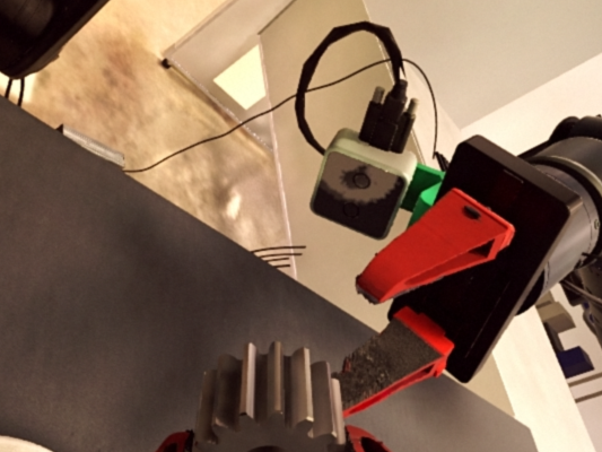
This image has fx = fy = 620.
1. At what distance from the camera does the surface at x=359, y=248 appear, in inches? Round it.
Close to 60 inches.
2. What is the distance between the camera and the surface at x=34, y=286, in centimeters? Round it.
28 centimeters from the camera.
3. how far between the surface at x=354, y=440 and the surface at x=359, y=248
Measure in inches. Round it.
Looks like 54 inches.
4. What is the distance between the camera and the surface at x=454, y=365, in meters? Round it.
Close to 0.30 meters.
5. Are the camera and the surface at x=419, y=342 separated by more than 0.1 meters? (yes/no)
yes
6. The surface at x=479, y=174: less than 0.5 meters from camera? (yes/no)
yes
